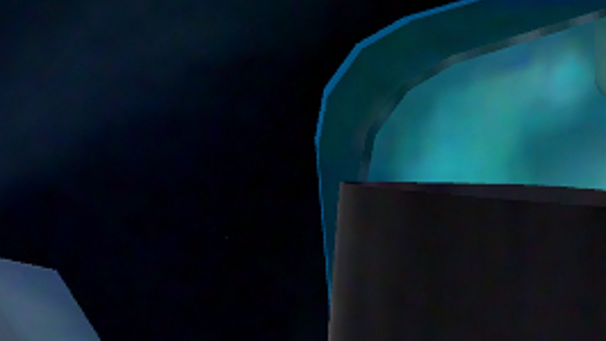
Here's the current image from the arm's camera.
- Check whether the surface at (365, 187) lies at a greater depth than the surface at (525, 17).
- no
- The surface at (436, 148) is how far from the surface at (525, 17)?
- roughly 0.015 meters
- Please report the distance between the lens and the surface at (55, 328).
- roughly 0.103 meters
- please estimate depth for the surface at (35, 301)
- roughly 0.105 meters
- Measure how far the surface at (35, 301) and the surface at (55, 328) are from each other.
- roughly 0.003 meters
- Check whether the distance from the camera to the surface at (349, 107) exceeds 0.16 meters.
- no
